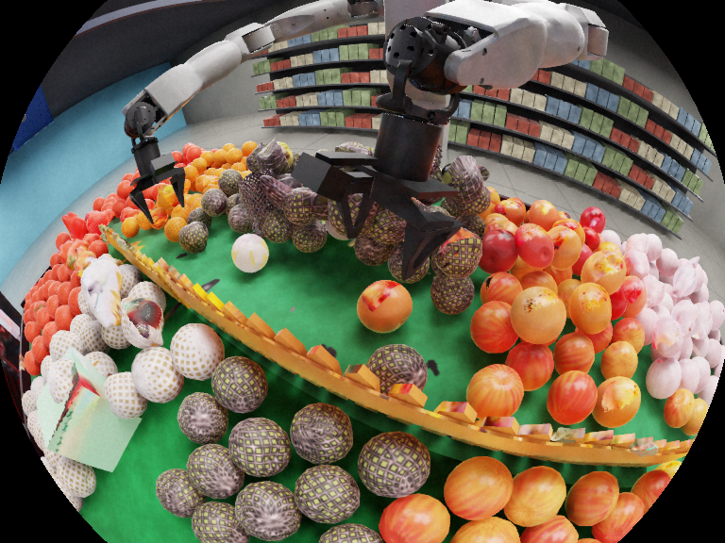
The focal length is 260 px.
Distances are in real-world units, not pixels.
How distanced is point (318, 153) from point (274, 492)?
320 millimetres

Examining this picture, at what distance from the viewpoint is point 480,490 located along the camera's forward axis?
0.517ft

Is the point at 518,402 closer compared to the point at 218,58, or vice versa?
the point at 518,402

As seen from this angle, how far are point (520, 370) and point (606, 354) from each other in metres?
0.202

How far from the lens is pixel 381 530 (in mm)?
160

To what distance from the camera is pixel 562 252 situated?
0.343m

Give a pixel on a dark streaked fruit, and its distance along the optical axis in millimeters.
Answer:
(467, 167), 377 millimeters

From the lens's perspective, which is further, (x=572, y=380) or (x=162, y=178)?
(x=162, y=178)

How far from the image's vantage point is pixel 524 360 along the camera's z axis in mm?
266

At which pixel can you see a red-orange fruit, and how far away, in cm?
[527, 237], 34.0 cm

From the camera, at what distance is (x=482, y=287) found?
1.269 ft

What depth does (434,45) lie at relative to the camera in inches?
5.20

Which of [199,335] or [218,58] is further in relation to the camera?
[218,58]

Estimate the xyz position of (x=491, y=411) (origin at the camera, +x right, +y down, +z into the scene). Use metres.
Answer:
(0.143, 0.156, 0.231)

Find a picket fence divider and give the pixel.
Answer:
(550,447)

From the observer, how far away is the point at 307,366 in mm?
230

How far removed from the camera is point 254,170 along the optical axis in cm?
59.0

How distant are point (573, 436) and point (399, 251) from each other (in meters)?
0.360

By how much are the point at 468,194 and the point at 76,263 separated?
3.179ft

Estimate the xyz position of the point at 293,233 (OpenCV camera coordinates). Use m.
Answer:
(-0.137, -0.075, 0.490)
